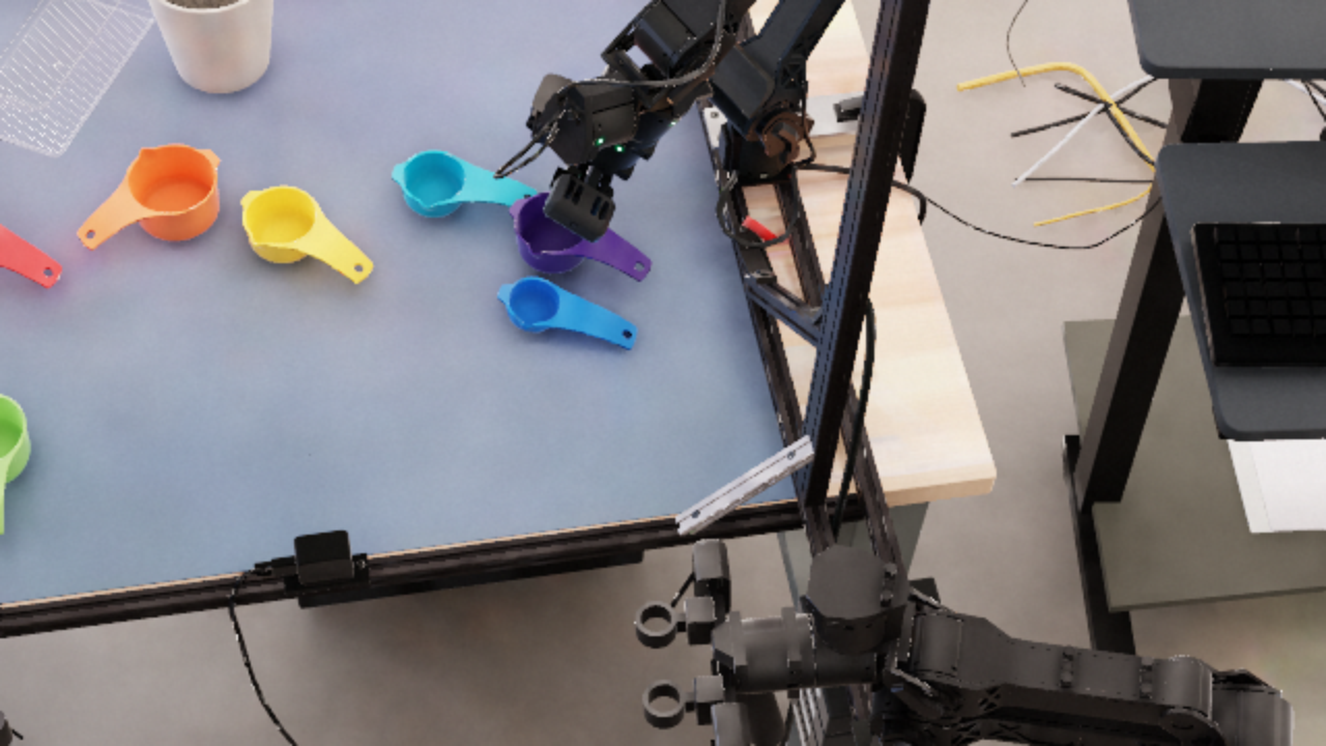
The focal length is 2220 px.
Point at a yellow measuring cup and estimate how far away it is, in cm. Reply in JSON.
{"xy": [278, 210], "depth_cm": 214.4}
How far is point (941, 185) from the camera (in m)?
3.31
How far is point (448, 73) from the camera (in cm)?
226.3
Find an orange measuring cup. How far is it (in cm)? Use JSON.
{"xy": [189, 185], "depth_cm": 216.5}
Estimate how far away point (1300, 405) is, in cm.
201.6
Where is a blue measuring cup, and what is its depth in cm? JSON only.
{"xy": [533, 307], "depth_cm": 210.2}
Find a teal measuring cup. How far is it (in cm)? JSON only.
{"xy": [425, 181], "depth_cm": 217.9}
